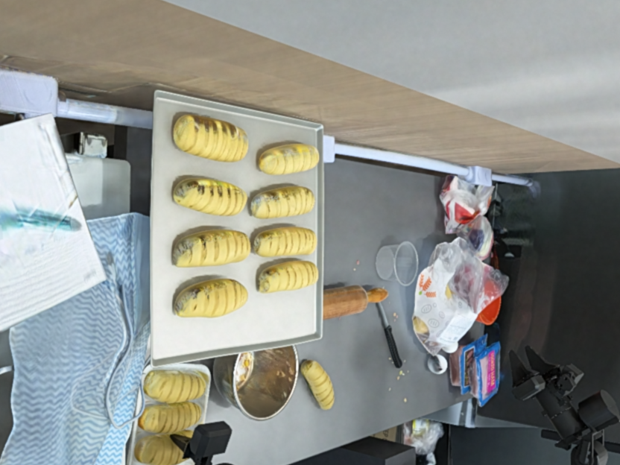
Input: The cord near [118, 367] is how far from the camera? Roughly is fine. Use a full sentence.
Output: The photo places the cord near [118, 367] at a depth of 0.9 m.
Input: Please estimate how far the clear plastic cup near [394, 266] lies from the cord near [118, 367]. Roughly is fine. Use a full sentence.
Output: A straight line from the clear plastic cup near [394, 266] to the cord near [118, 367] would be 0.8 m long.
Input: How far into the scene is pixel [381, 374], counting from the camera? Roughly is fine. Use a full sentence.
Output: Pixel [381, 374] appears at a camera distance of 1.6 m.
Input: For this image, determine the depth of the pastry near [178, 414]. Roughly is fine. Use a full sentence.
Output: The photo places the pastry near [178, 414] at a depth of 1.1 m.
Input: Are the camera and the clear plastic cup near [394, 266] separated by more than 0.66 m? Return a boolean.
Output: True
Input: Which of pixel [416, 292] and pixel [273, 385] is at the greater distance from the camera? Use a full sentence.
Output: Looking at pixel [416, 292] and pixel [273, 385], the one further back is pixel [416, 292].
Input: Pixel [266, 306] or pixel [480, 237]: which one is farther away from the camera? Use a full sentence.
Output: Comparing pixel [266, 306] with pixel [480, 237], the object at greater depth is pixel [480, 237].
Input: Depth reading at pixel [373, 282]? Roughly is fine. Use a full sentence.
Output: Relative to the camera, pixel [373, 282] sits at a depth of 1.6 m.
